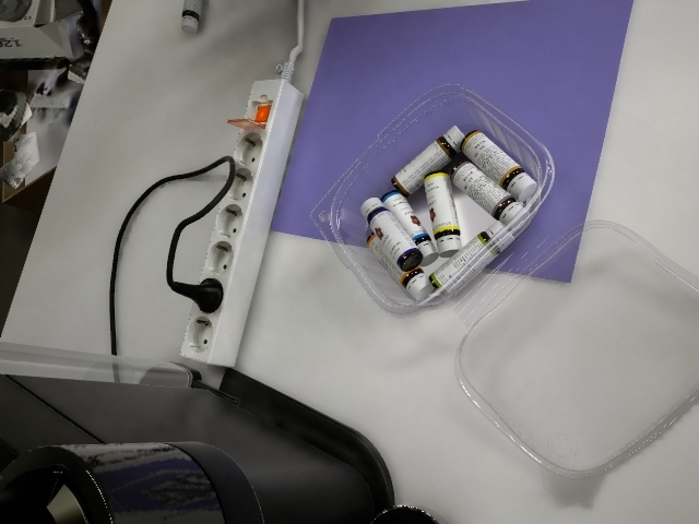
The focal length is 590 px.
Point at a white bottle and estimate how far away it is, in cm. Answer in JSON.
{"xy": [470, 145], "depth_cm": 52.7}
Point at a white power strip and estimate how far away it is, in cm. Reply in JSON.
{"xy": [220, 330], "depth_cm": 62.2}
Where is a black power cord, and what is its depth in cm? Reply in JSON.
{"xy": [193, 219], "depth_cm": 56.0}
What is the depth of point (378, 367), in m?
0.555
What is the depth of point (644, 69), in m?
0.490
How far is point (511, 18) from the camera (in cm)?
56.6
